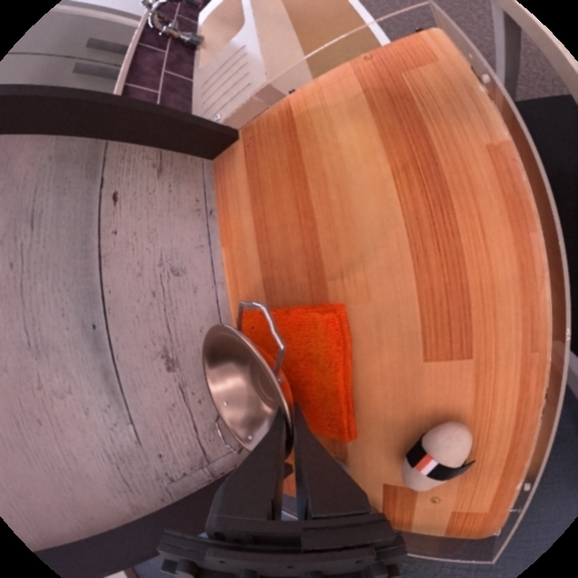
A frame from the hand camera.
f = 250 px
(1) Checking: how far is the silver metal container seen at (227, 352) from my camera right now?
a: 4 inches b: 7 inches c: 14 inches d: 29 inches
Solution: b
(2) Checking: how far is the rice ball seen at (446, 439) from my camera right now?
a: 8 inches b: 4 inches
Solution: b
(3) Checking: how far is the spot at pixel (208, 467) from my camera right now?
a: 15 inches b: 8 inches c: 11 inches d: 22 inches
Solution: b
(4) Checking: how far is the spot at pixel (187, 309) from my camera right now?
a: 4 inches b: 6 inches c: 3 inches d: 8 inches
Solution: d
(5) Checking: how far is the spot at pixel (256, 341) from my camera right now?
a: 8 inches b: 6 inches c: 12 inches
Solution: a
(6) Checking: how far is the spot at pixel (350, 358) from my camera right now?
a: 25 inches b: 7 inches c: 13 inches
Solution: b
(7) Estimate the distance between the camera and the spot at pixel (246, 527). No need to be exact.
Solution: 2 inches
(8) Of the spot at pixel (202, 461) and the spot at pixel (24, 356), which has the smaller depth?
a: the spot at pixel (24, 356) b: the spot at pixel (202, 461)
Solution: a
